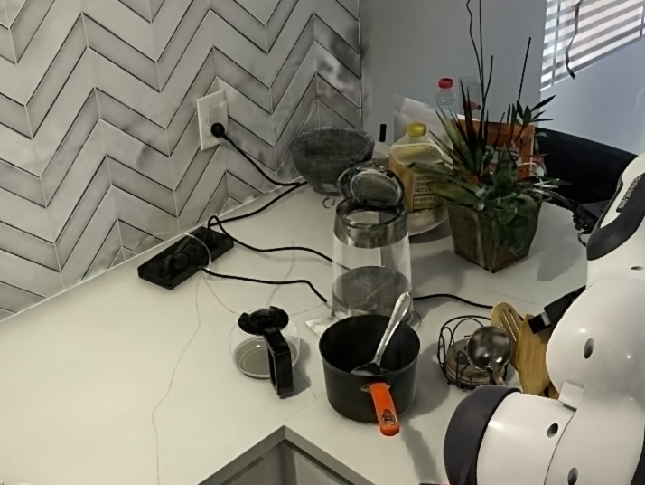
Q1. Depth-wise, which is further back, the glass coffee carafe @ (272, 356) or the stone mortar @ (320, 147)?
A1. The more distant is the stone mortar.

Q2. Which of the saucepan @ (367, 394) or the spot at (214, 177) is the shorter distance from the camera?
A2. It looks like the saucepan @ (367, 394) is nearer.

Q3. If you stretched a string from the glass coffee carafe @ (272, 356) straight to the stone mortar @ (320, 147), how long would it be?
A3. Close to 0.81 m.

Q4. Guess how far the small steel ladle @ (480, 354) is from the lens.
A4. Close to 1.38 m.

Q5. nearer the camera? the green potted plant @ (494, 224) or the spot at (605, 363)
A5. Pretty sure it's the spot at (605, 363).

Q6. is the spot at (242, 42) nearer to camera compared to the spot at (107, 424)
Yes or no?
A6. no

